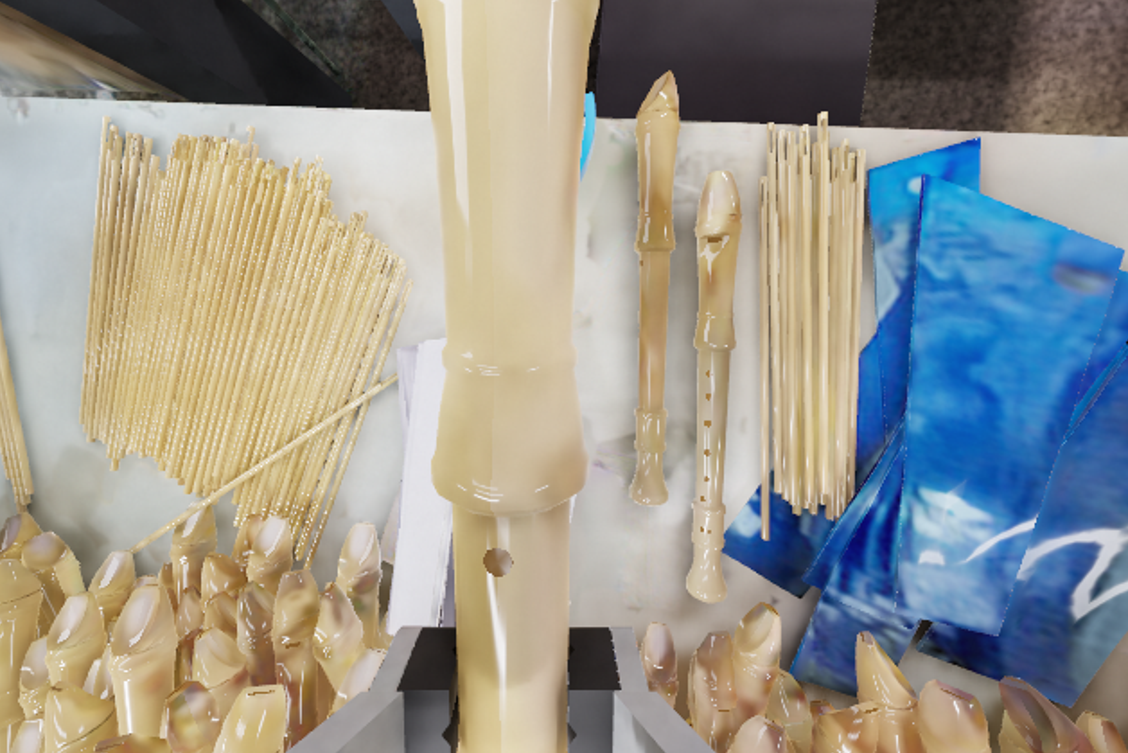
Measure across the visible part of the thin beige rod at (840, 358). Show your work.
Actual size ~ 28.4 cm
Endpoints: (838, 517), (845, 138)
Apparent size = sqrt((845 - 838)**2 + (517 - 138)**2) = 379 px
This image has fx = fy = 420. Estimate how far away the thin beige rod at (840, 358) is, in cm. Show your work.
Distance = focal length * actual size / apparent size = 420 * 28.4 / 379 = 31.5 cm
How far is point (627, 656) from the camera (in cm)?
8.2
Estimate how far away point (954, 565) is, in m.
0.301
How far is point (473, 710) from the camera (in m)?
0.076
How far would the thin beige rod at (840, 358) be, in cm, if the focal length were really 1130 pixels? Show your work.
Distance = focal length * actual size / apparent size = 1130 * 28.4 / 379 = 84.7 cm
